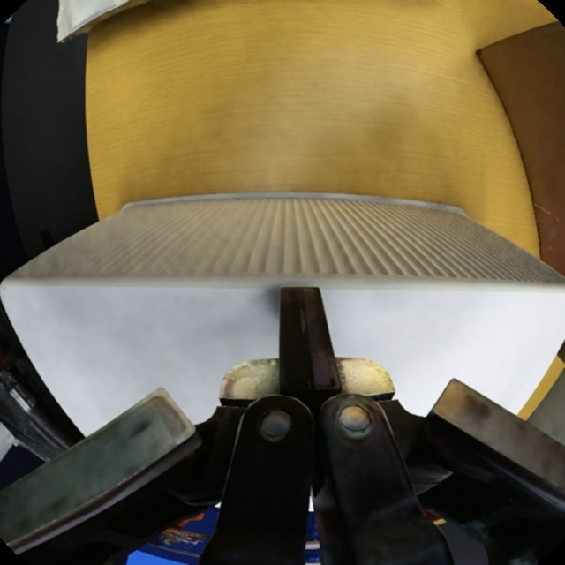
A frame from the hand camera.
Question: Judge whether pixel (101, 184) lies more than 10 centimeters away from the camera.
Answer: Yep

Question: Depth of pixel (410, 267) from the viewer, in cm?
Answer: 9.4 centimeters

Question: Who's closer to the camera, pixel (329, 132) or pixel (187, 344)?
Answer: Pixel (187, 344)

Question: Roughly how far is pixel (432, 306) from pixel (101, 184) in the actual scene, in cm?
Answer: 30.0 centimeters

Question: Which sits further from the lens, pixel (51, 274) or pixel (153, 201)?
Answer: Pixel (153, 201)

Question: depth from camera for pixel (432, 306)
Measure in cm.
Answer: 8.7 centimeters

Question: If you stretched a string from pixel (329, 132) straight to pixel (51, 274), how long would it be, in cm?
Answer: 22.3 centimeters

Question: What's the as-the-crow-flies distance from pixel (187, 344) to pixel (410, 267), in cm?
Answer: 9.3 centimeters

